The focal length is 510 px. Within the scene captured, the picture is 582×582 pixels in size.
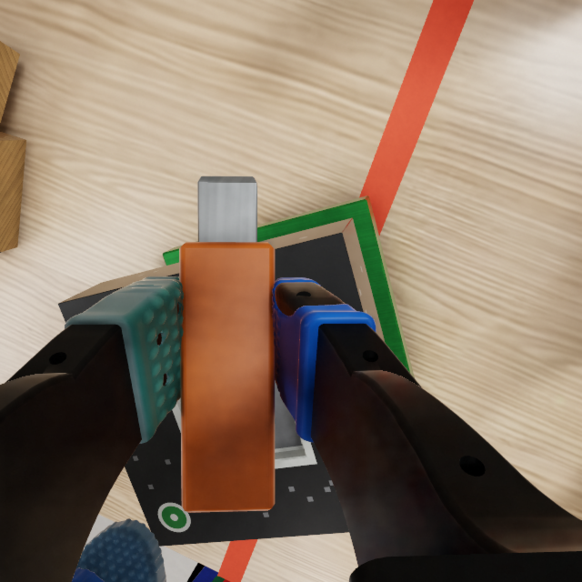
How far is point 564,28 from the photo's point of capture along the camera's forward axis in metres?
0.255

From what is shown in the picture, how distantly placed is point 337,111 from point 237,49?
6.7cm

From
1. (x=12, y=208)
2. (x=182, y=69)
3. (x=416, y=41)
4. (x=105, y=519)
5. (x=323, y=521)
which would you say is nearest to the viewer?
(x=323, y=521)

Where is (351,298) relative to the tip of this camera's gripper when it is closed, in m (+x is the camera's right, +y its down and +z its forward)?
(0.037, 0.001, 0.072)

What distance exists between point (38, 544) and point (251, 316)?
0.178 feet

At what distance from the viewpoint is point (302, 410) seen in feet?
0.335

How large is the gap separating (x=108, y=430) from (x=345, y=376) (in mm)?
43

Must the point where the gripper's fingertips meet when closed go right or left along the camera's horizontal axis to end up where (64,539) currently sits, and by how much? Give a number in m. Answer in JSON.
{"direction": "left", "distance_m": 0.021}

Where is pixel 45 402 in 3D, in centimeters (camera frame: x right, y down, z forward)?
(-3.3, 1.5, 7.0)

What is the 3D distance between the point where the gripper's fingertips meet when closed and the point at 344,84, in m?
0.205

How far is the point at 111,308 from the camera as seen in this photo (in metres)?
0.092

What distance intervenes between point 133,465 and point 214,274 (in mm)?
171

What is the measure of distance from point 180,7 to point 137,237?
0.462ft

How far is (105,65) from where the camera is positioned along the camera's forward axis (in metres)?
0.313

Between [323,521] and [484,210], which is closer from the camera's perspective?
[323,521]

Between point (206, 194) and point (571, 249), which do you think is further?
point (571, 249)

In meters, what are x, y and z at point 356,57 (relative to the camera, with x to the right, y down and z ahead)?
(0.035, -0.127, 0.280)

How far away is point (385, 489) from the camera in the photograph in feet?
0.225

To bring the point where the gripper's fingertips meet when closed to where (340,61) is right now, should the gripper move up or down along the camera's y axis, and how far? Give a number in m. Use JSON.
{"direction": "up", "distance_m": 0.128}

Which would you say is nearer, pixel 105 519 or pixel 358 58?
pixel 358 58

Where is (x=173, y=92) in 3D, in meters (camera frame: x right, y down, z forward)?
(-0.071, -0.119, 0.309)

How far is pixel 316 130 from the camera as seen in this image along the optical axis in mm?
296

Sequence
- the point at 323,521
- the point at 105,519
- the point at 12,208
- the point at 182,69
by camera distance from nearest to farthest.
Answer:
the point at 323,521, the point at 182,69, the point at 12,208, the point at 105,519

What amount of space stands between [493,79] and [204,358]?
9.39 inches

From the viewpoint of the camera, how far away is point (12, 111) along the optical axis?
33.6 centimetres

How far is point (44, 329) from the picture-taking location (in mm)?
382

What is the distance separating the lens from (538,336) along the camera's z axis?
0.302 m
